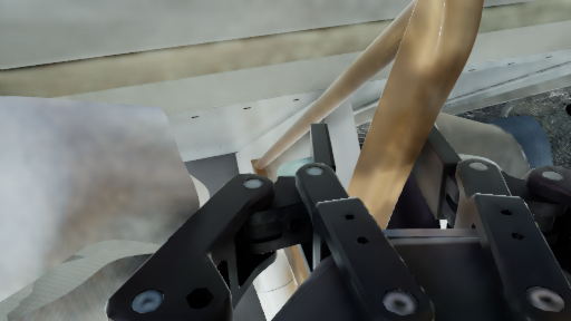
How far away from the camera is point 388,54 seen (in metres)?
0.149

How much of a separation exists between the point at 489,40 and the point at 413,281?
9.57 inches

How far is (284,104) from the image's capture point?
0.925 ft

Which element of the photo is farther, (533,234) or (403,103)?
(403,103)

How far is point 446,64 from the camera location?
0.121 m

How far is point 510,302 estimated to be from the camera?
0.076 meters

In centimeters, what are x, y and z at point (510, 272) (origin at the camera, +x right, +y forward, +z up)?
(4.3, 8.1, -2.1)

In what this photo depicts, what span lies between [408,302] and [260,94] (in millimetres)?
183

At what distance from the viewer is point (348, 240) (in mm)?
91

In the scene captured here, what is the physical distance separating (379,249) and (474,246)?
2.5 cm

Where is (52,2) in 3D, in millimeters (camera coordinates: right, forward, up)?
(-73, 135, 50)

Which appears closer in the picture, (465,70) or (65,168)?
(65,168)

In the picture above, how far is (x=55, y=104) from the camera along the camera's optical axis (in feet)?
0.320

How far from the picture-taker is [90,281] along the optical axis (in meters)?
0.104

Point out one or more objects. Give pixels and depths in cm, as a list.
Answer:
- wooden clothes hanger [405,125]: 14.0 cm

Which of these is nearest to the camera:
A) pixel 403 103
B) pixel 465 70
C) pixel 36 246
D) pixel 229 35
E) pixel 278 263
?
pixel 36 246

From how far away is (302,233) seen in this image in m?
0.129

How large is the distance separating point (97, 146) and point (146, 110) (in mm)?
14
